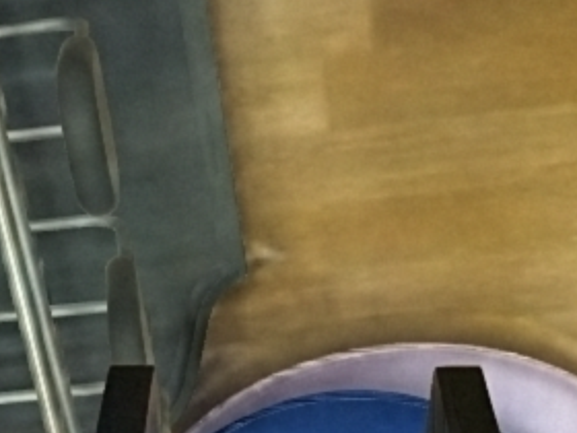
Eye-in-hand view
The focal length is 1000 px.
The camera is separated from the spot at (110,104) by 13 inches.
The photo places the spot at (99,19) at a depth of 13 inches.
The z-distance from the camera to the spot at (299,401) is 15 inches.
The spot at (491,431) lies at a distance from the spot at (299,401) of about 9 inches.
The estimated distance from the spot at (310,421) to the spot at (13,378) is 5 inches.
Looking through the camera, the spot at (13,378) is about 14 inches away.
